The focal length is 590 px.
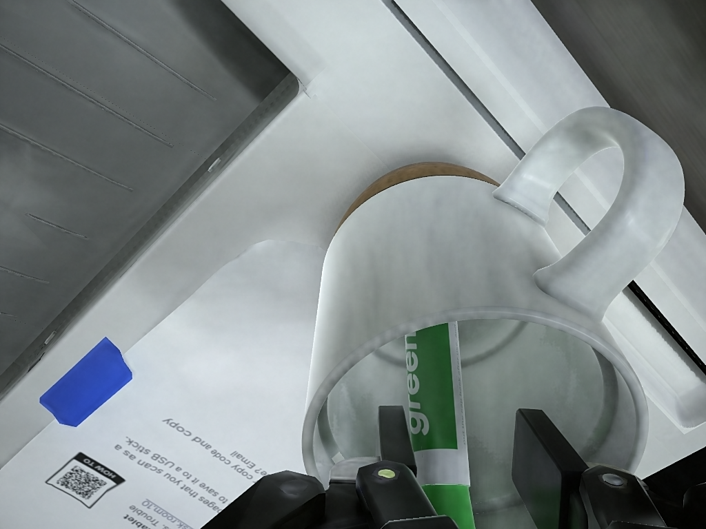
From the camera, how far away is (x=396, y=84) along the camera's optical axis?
8.52 inches

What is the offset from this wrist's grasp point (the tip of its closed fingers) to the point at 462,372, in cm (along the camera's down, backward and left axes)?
(-0.7, -6.7, -1.4)

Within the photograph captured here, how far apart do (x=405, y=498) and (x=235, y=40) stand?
0.815 ft

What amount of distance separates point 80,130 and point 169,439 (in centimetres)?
16.7

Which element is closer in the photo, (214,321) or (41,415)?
(214,321)

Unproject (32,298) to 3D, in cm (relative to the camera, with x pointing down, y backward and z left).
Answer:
(2.2, -37.6, 20.4)

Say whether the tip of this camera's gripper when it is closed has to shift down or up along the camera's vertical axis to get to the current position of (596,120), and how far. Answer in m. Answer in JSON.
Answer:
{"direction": "up", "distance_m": 0.089}

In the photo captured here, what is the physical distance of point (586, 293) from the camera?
0.457ft

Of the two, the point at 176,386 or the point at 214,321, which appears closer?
the point at 214,321

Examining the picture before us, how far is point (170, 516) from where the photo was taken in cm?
34.3

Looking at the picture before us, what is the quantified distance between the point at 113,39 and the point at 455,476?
242 mm

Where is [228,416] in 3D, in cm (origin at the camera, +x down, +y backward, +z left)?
(7.8, -30.2, 6.4)

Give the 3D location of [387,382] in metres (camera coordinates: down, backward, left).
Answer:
(0.045, -0.223, -0.013)

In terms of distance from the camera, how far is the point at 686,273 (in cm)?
26.7

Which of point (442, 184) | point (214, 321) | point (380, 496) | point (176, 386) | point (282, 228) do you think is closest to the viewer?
point (380, 496)

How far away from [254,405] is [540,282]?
0.639 ft

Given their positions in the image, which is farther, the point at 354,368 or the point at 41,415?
the point at 41,415

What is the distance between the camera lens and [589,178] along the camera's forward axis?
0.24 meters

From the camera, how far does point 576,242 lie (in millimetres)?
249

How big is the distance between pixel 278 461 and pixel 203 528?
0.751ft

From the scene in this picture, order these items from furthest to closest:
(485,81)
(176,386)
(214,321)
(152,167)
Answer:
(152,167)
(176,386)
(214,321)
(485,81)

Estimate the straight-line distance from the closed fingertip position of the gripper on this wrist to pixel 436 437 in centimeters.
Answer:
0.7

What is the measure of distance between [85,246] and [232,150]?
0.11 metres

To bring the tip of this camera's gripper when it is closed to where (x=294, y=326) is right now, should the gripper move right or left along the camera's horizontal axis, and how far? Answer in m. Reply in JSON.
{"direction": "left", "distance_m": 0.056}

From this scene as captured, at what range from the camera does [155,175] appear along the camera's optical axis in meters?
0.34

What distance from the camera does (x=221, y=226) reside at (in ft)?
0.81

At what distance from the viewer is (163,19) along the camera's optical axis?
0.901ft
